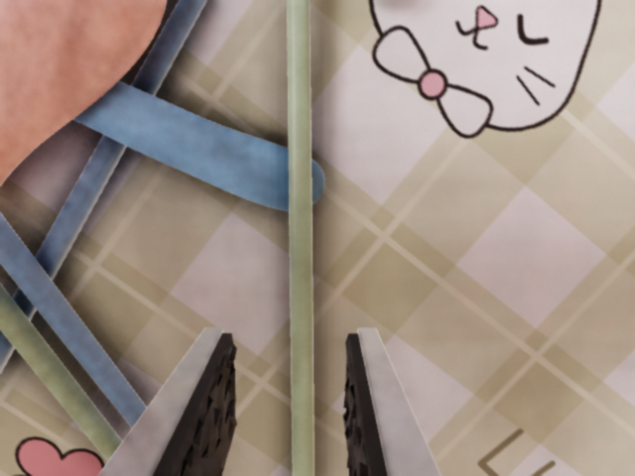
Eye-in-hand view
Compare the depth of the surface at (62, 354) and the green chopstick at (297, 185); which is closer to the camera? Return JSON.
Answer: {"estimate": "green chopstick at (297, 185)"}
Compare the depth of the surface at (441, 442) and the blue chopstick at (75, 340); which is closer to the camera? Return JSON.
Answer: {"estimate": "blue chopstick at (75, 340)"}
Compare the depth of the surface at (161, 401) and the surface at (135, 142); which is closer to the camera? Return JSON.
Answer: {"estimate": "surface at (161, 401)"}
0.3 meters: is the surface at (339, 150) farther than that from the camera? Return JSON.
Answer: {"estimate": false}
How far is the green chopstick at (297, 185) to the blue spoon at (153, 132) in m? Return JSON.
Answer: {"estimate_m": 0.040}
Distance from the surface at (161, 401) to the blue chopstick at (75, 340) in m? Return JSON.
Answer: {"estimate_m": 0.083}
